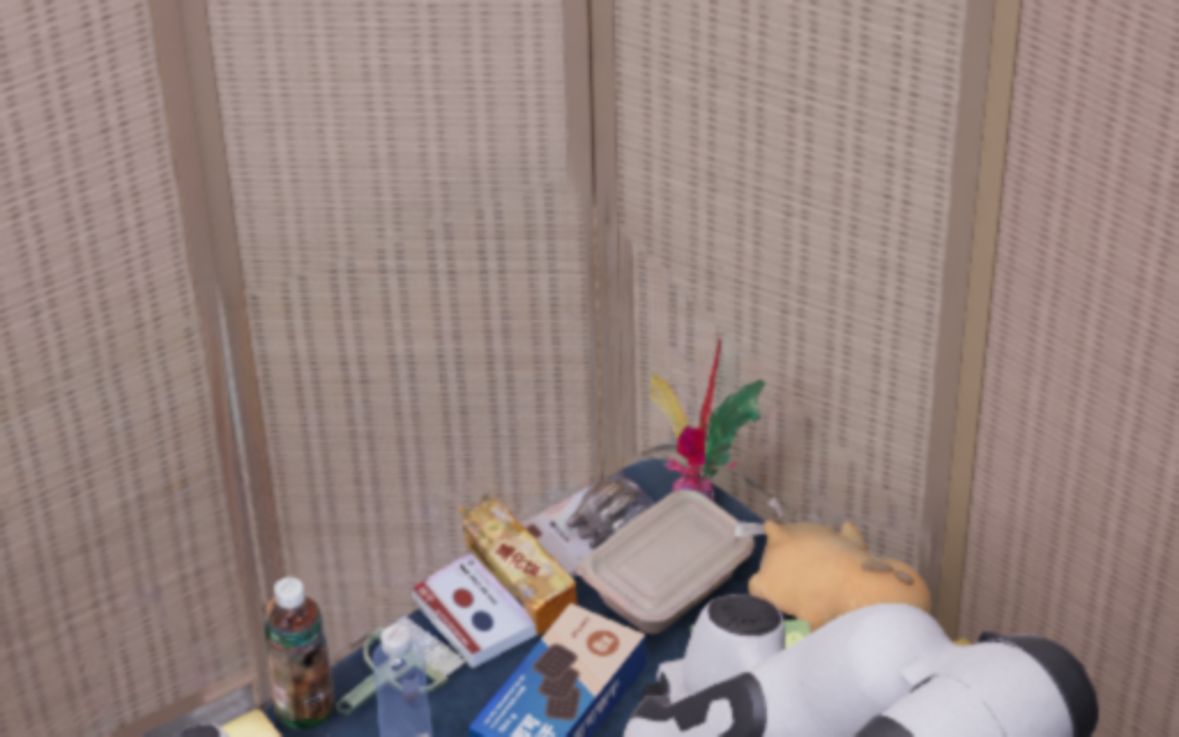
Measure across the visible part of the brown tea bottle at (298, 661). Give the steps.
Physical size ≈ 6.4 cm
Edges: (269, 666), (328, 657)
Size in the image = sqrt((328 - 269)^2 + (666 - 657)^2) = 60 px
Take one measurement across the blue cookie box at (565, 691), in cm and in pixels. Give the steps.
Physical size ≈ 10.8 cm
Edges: (525, 658), (600, 720)
Size in the image = sqrt((600 - 525)^2 + (720 - 658)^2) = 97 px
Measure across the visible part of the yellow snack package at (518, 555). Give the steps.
Physical size ≈ 6.1 cm
Edges: (495, 575), (536, 541)
Size in the image = sqrt((536 - 495)^2 + (575 - 541)^2) = 53 px
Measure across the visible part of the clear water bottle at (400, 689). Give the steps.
Physical size ≈ 5.3 cm
Edges: (375, 692), (425, 687)
Size in the image = sqrt((425 - 375)^2 + (692 - 687)^2) = 50 px
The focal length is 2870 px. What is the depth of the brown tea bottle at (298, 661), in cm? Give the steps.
Distance = focal length * physical size / size in the image = 2870 * 6.4 / 60 = 306.1 cm
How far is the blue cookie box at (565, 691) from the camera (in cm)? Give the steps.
Distance = focal length * physical size / size in the image = 2870 * 10.8 / 97 = 319.5 cm
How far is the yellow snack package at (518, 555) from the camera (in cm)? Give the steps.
Distance = focal length * physical size / size in the image = 2870 * 6.1 / 53 = 330.3 cm
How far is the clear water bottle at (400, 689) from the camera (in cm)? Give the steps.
Distance = focal length * physical size / size in the image = 2870 * 5.3 / 50 = 304.2 cm
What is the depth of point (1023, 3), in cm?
298.8
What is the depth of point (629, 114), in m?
3.38
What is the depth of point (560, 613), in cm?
325.9
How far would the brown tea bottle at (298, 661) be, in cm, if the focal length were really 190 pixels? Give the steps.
Distance = focal length * physical size / size in the image = 190 * 6.4 / 60 = 20.3 cm
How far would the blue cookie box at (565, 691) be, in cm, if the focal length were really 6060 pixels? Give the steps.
Distance = focal length * physical size / size in the image = 6060 * 10.8 / 97 = 674.7 cm
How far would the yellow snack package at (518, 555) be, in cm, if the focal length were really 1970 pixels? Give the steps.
Distance = focal length * physical size / size in the image = 1970 * 6.1 / 53 = 226.7 cm
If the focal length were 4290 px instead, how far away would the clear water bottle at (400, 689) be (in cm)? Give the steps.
Distance = focal length * physical size / size in the image = 4290 * 5.3 / 50 = 454.7 cm
